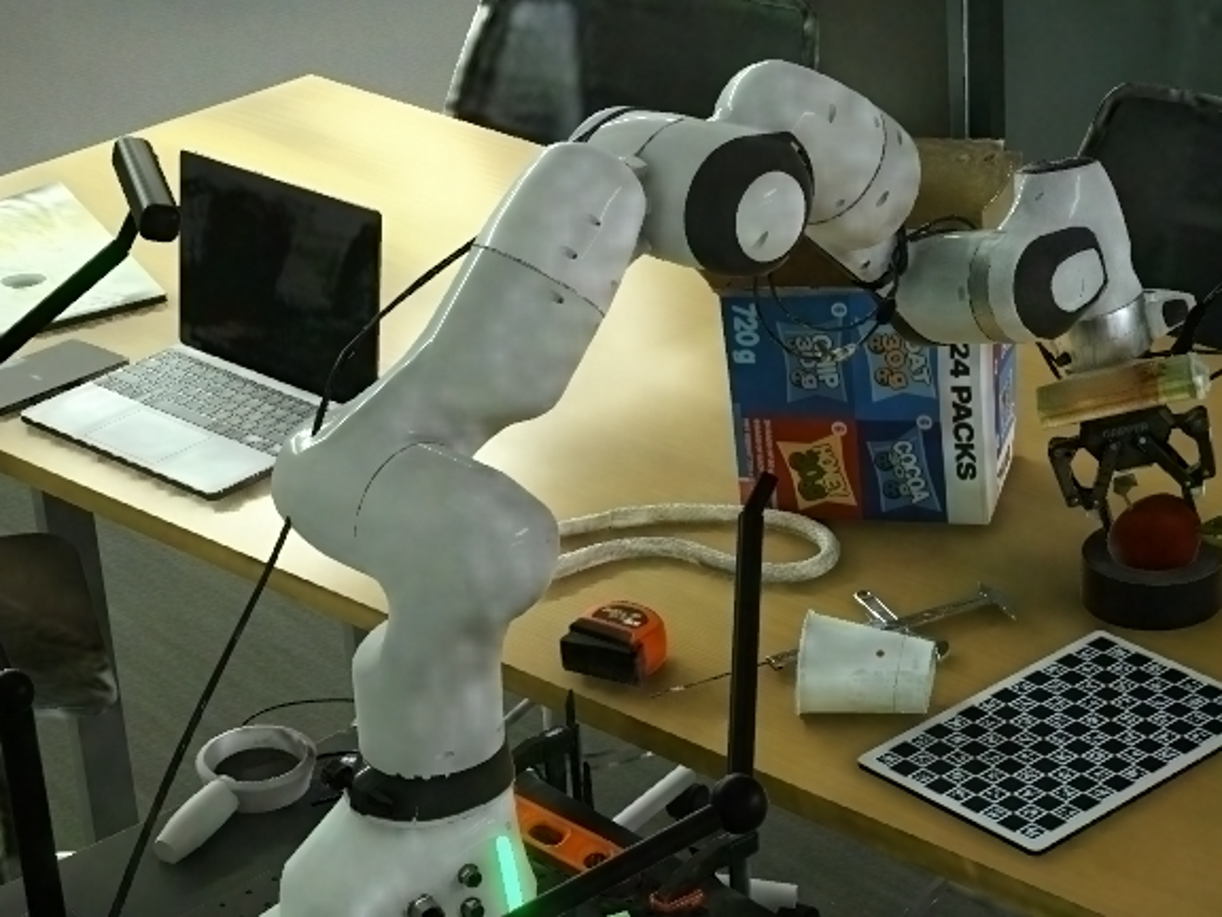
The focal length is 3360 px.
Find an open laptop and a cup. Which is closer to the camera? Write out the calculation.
Open laptop: at (291, 319), depth ≈ 344.3 cm
Cup: at (879, 667), depth ≈ 278.8 cm
Comparison: 278.8 < 344.3
Closer: cup
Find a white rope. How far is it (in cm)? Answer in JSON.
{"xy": [709, 561], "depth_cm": 306.8}
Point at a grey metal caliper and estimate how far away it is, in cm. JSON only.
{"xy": [993, 595], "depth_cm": 297.8}
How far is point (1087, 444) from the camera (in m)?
2.92
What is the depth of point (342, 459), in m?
2.44
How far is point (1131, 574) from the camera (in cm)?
292.5
